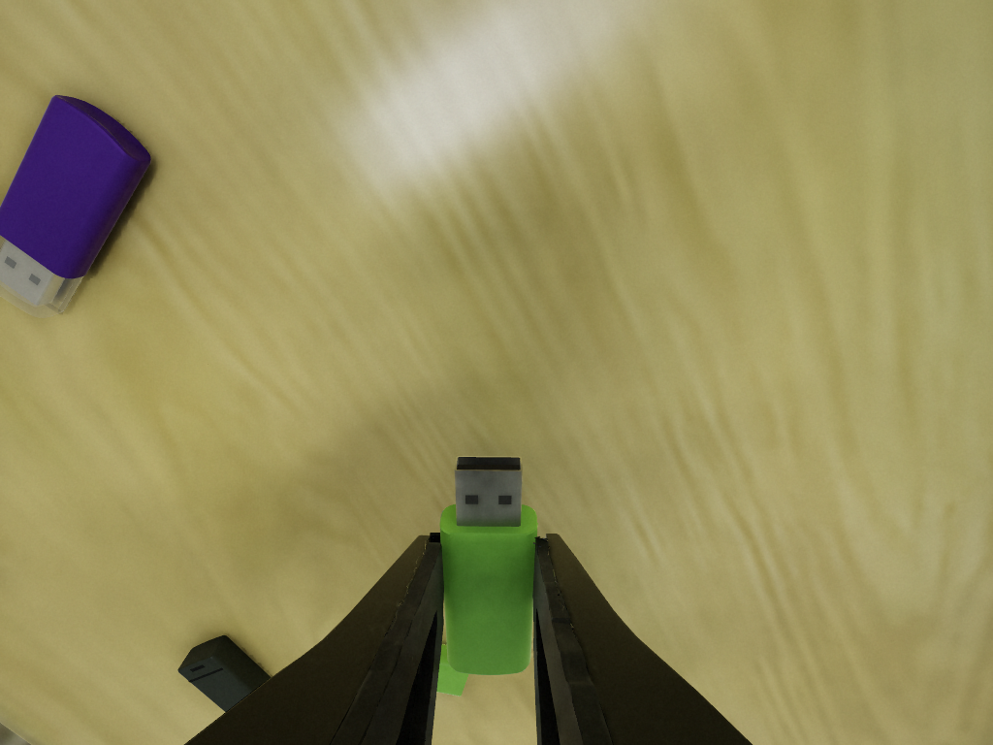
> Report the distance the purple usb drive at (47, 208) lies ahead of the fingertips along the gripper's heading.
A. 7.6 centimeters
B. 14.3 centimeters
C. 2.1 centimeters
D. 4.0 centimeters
D
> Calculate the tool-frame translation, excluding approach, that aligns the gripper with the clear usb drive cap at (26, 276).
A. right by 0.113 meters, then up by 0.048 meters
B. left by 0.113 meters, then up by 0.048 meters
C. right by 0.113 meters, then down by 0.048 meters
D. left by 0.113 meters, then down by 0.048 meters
B
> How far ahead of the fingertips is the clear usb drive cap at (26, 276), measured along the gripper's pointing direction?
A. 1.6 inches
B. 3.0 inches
A
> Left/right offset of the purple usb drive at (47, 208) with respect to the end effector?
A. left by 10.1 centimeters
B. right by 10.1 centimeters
A
